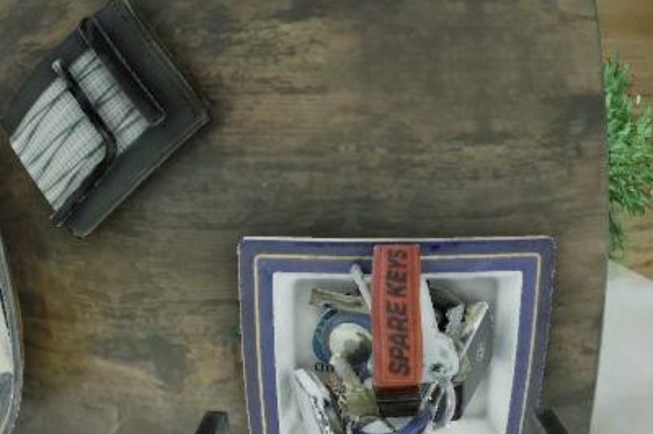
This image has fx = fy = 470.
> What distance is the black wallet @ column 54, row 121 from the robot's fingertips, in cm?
22.3 cm
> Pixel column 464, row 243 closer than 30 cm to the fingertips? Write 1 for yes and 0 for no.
1
